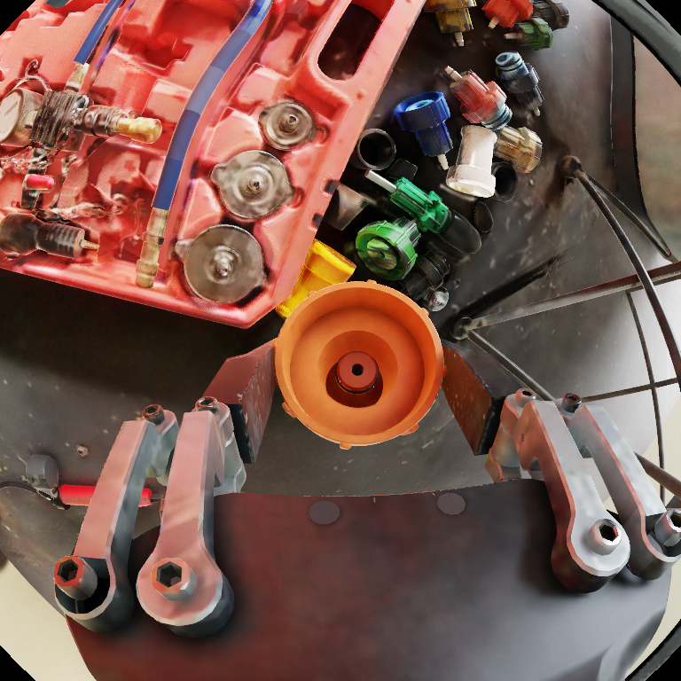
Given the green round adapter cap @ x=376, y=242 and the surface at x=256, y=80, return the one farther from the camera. The farther one is the green round adapter cap @ x=376, y=242.
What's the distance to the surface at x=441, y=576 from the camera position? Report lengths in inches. It's about 1.2 in away.
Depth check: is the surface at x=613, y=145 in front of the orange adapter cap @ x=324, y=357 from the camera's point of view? no
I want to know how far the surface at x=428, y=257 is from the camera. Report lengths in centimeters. 31.5 cm.
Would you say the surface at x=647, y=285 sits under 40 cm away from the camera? yes
